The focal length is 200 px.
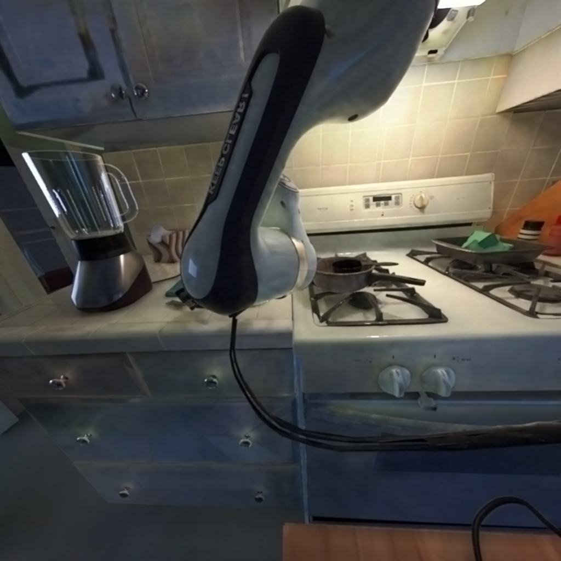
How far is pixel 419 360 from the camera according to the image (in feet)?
1.19

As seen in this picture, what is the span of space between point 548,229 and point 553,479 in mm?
727

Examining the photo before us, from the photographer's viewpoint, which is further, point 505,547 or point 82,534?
point 82,534

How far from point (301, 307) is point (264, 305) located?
0.09 meters

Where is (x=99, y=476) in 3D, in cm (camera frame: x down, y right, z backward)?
(67.4, -62.2, -69.1)

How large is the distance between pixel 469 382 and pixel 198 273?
1.619 ft

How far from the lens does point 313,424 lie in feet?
1.42

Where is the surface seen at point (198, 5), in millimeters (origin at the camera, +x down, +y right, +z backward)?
(-602, -181, -440)

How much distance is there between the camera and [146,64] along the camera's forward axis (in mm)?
484

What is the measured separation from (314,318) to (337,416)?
19.3cm

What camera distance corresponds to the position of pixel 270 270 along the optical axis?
21.1cm

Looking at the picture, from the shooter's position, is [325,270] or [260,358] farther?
[325,270]

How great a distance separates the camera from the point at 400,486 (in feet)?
1.66

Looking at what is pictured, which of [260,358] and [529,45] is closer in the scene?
[260,358]

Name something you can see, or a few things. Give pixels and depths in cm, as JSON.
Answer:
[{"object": "blender jug", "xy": [75, 207], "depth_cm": 45.6}, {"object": "burner grate", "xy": [461, 276], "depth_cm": 56.6}, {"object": "dark baking pan", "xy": [531, 251], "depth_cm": 55.0}, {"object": "counter drawer", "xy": [115, 420], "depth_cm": 55.5}]

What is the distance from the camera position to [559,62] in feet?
1.83

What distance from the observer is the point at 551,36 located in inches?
22.46

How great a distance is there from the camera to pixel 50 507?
86.4cm
